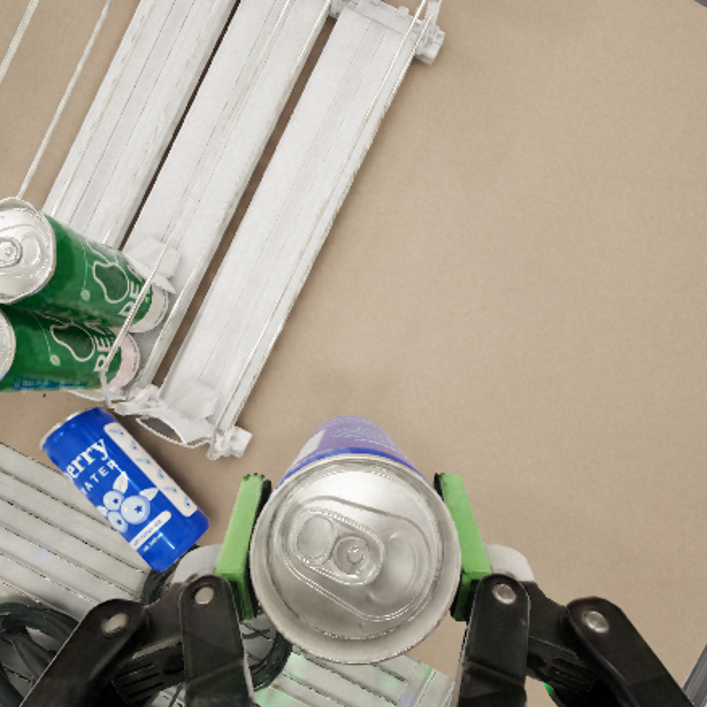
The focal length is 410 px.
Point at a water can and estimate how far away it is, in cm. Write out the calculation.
Position in the image: (381, 531)
Edges: (281, 481), (432, 632)
Span in the image = √((432 − 281)² + (632 − 481)²) = 214 px
Real span ≈ 5.2 cm
Depth = focal length × real span ÷ span in the image = 410 × 5.2 ÷ 214 = 10.0 cm
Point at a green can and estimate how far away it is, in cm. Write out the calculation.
Position in the image: (7, 267)
Edges: (21, 308), (68, 226)
Span in the image = √((68 − 21)² + (308 − 226)²) = 95 px
Real span ≈ 5.0 cm
Depth = focal length × real span ÷ span in the image = 410 × 5.0 ÷ 95 = 21.6 cm
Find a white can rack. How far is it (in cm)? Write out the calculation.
Position in the image: (115, 173)
Edges: (87, 115), (329, 232)
Span in the image = √((329 − 87)² + (232 − 115)²) = 269 px
Real span ≈ 21.9 cm
Depth = focal length × real span ÷ span in the image = 410 × 21.9 ÷ 269 = 33.4 cm
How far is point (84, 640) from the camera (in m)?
0.088
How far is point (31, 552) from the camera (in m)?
0.491
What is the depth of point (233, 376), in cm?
33.6
